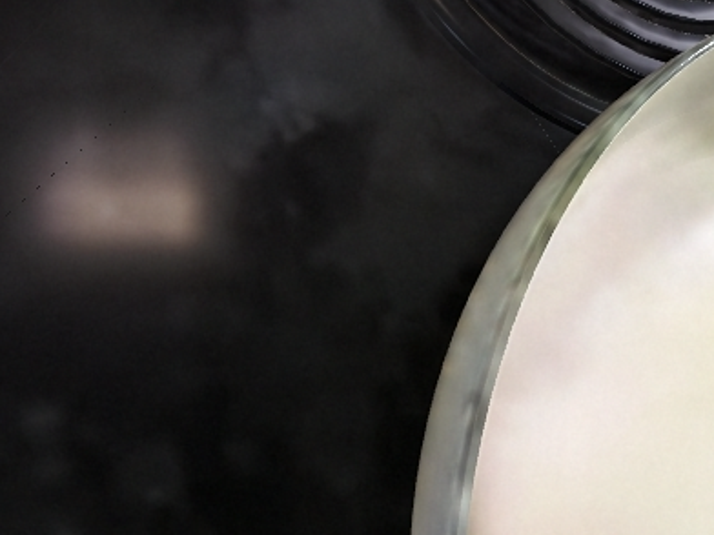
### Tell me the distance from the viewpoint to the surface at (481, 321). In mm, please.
~134 millimetres

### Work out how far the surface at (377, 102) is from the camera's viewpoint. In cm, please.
~19.5 centimetres

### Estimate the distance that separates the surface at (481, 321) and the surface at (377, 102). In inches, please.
~3.4 inches

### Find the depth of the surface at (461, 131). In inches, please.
~8.0 inches

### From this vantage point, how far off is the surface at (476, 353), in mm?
~130 millimetres

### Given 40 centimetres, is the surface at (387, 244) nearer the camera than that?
Yep

